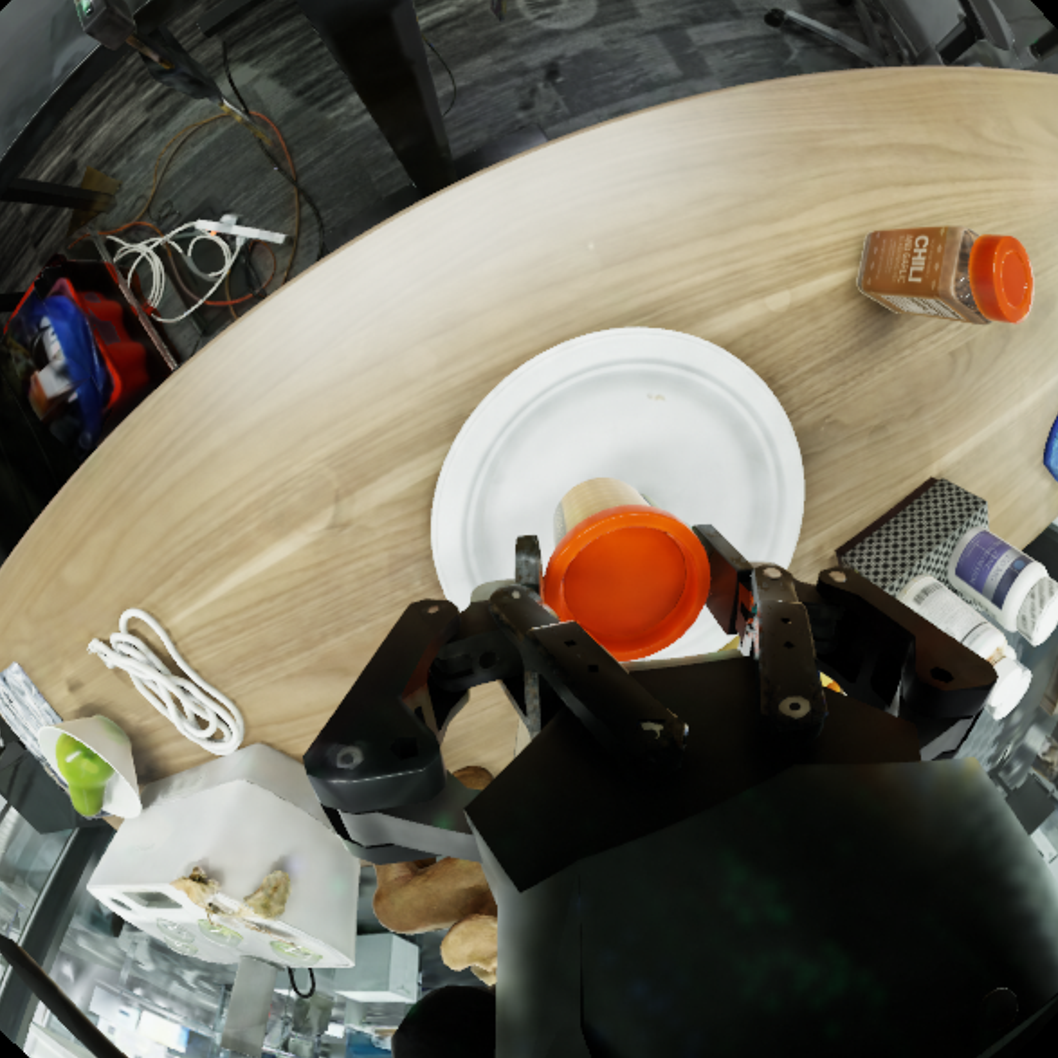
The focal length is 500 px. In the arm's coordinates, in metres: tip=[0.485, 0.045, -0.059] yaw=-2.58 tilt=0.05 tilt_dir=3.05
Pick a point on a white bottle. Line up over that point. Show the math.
White bottle: at (997, 579)
Where the gripper would land: (598, 521)
Error right in the picture ~ 0.253 m
Error up in the picture ~ -0.050 m
Picture right, in the arm's axes = (cos(yaw), sin(yaw)) = (cos(-2.58), sin(-2.58)) = (-0.846, -0.533)
Picture up, in the arm's axes = (-sin(yaw), cos(yaw)) = (0.533, -0.846)
Move = error right * picture right + error up * picture up = 0.253 * (-0.846, -0.533) + (-0.050) * (0.533, -0.846) = (-0.241, -0.093) m
Target = tip + move = (0.485, 0.045) + (-0.241, -0.093) = (0.244, -0.048) m
Length of the move = sqrt((-0.241)**2 + (-0.093)**2) = 0.258 m
Lined up to begin with (within 0.02 m)? 0.258 >= 0.02, so no
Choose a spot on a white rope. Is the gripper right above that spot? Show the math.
White rope: at (143, 665)
Where the gripper would land: (598, 521)
Error right in the picture ~ -0.307 m
Error up in the picture ~ -0.113 m
Picture right, in the arm's axes = (cos(yaw), sin(yaw)) = (cos(-2.58), sin(-2.58)) = (-0.846, -0.533)
Picture up, in the arm's axes = (-sin(yaw), cos(yaw)) = (0.533, -0.846)
Move = error right * picture right + error up * picture up = -0.307 * (-0.846, -0.533) + (-0.113) * (0.533, -0.846) = (0.199, 0.259) m
Target = tip + move = (0.485, 0.045) + (0.199, 0.259) = (0.684, 0.304) m
Length of the move = sqrt(0.199**2 + 0.259**2) = 0.327 m
Lined up (within 0.02 m)? 0.327 >= 0.02, so no
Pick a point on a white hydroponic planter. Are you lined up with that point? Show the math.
White hydroponic planter: at (253, 839)
Where the gripper would land: (598, 521)
Error right in the picture ~ -0.230 m
Error up in the picture ~ -0.217 m
Picture right, in the arm's axes = (cos(yaw), sin(yaw)) = (cos(-2.58), sin(-2.58)) = (-0.846, -0.533)
Picture up, in the arm's axes = (-sin(yaw), cos(yaw)) = (0.533, -0.846)
Move = error right * picture right + error up * picture up = -0.230 * (-0.846, -0.533) + (-0.217) * (0.533, -0.846) = (0.079, 0.306) m
Target = tip + move = (0.485, 0.045) + (0.079, 0.306) = (0.564, 0.351) m
Length of the move = sqrt(0.079**2 + 0.306**2) = 0.316 m
Lined up (within 0.02 m)? 0.316 >= 0.02, so no
